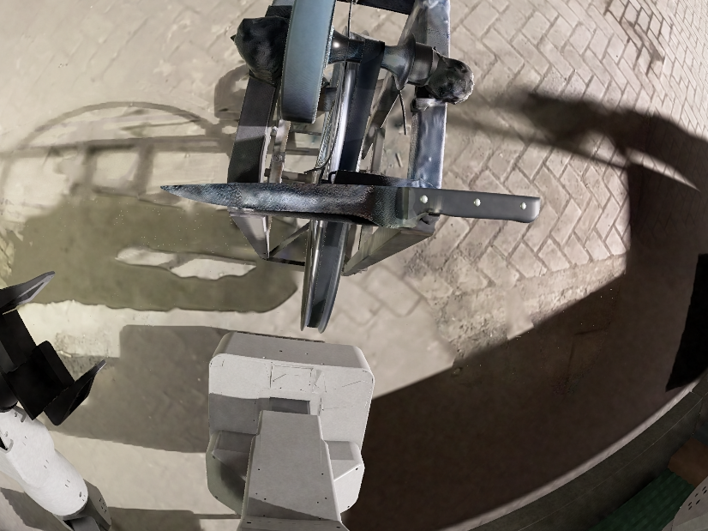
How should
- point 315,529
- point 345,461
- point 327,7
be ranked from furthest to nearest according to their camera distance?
point 345,461 > point 315,529 > point 327,7

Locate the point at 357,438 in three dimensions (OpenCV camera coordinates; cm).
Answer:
(1.3, 56.9, 105.6)

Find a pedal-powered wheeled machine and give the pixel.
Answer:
[279, 72]

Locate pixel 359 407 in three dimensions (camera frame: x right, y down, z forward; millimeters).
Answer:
(17, 446, 1036)

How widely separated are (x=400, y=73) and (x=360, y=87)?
31mm

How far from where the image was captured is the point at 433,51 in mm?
210

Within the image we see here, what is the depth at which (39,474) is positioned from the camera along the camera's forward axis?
0.273 meters

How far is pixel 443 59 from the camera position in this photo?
21.4cm

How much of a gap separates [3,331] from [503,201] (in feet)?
1.446

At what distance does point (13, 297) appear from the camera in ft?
0.661

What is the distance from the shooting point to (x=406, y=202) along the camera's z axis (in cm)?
22.9

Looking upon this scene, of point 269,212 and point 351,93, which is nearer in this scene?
point 269,212

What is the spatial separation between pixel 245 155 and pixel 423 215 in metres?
0.132

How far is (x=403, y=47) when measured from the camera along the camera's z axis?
20.9 centimetres

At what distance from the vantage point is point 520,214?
0.781 feet

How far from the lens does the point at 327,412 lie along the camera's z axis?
3.353 feet

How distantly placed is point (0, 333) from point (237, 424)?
0.901 meters

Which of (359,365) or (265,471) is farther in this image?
(359,365)
